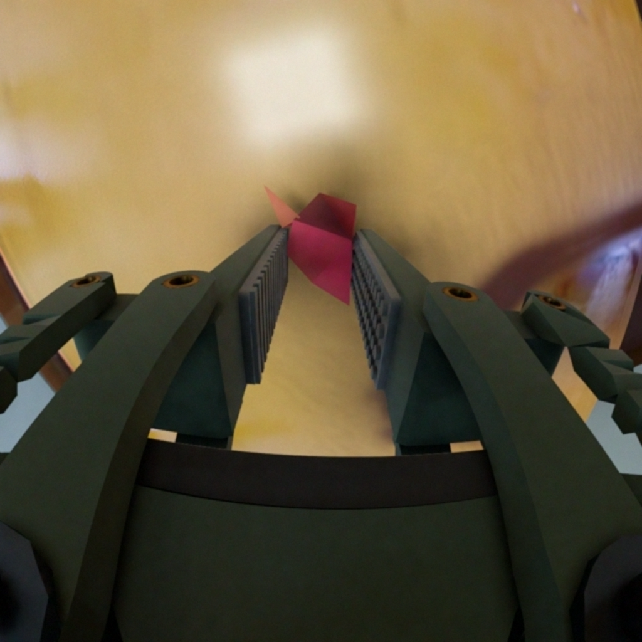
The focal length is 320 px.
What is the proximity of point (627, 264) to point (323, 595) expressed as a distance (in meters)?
0.294

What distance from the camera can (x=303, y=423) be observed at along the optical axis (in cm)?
24.5

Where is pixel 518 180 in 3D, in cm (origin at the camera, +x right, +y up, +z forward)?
(11.0, 7.8, 14.0)

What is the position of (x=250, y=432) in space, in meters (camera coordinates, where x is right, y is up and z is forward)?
(-0.060, -0.094, 0.252)

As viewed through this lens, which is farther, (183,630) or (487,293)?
(487,293)

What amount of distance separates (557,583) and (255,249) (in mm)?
84

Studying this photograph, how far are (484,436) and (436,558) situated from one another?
13 millimetres

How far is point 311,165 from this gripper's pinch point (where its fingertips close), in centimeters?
5.5

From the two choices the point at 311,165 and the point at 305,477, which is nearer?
the point at 305,477

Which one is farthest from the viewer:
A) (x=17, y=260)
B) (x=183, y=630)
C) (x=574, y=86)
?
(x=17, y=260)

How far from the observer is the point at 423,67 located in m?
0.111

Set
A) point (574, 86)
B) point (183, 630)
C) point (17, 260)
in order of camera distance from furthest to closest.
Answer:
point (17, 260) > point (574, 86) > point (183, 630)

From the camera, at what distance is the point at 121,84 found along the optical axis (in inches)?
4.21

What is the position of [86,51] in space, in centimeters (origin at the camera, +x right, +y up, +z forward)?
(-12.6, 14.5, 9.1)

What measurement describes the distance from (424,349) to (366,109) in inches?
5.14

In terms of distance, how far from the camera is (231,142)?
132 mm

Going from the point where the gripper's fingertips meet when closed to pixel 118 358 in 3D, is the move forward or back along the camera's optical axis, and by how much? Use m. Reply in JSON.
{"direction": "back", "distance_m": 0.093}

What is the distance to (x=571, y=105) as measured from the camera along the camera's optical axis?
110 millimetres

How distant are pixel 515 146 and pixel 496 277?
8.1 centimetres

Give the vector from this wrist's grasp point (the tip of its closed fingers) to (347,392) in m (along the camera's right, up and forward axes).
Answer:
(0.019, -0.076, 0.106)

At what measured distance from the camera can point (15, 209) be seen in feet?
0.441

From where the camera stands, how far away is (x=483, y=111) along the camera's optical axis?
121mm

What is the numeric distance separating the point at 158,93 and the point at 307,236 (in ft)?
0.367

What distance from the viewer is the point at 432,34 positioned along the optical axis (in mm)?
100

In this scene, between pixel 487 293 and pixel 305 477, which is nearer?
pixel 305 477

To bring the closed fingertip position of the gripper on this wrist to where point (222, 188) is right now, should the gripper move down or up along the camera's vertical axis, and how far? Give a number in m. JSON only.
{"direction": "up", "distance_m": 0.043}

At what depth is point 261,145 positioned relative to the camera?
0.438 ft
